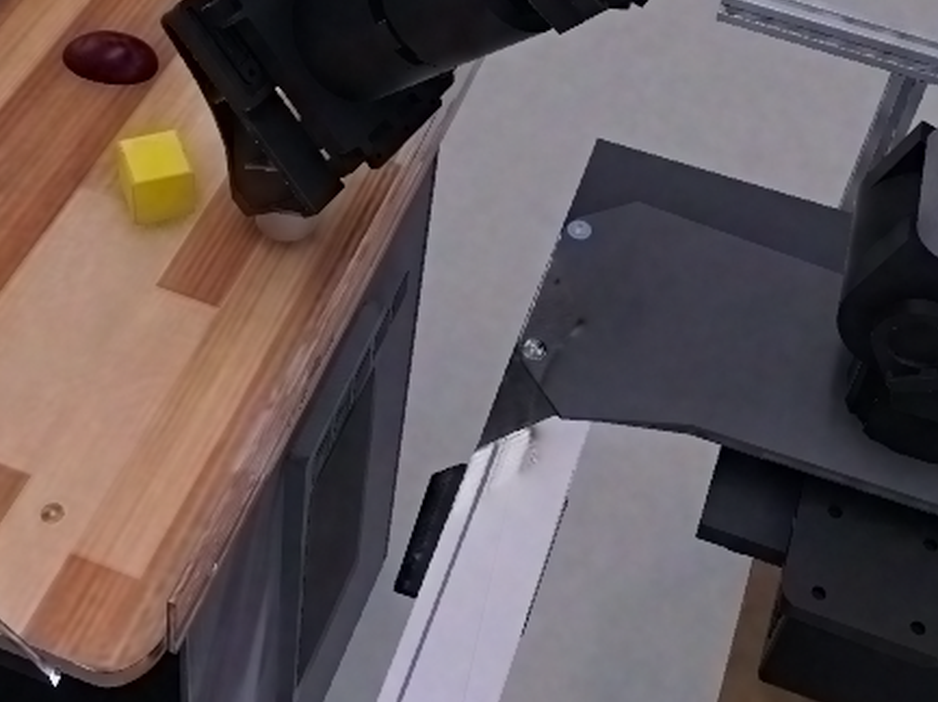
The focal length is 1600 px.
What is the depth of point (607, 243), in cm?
72.3
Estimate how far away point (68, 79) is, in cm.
80.2
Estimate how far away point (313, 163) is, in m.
0.65
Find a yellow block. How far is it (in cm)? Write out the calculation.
Position in the image: (163, 176)
Edge pixels: (148, 134), (165, 218)
Apparent span = √((165 - 148)² + (218 - 134)²) = 86 px
Real span ≈ 3.9 cm
Depth = focal length × real span / apparent span = 1600 × 3.9 / 86 = 72.6 cm
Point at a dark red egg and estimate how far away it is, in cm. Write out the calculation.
Position in the image: (105, 46)
Edge pixels: (61, 57), (157, 57)
Apparent span = 157 - 61 = 96 px
Real span ≈ 4.8 cm
Depth = focal length × real span / apparent span = 1600 × 4.8 / 96 = 80.0 cm
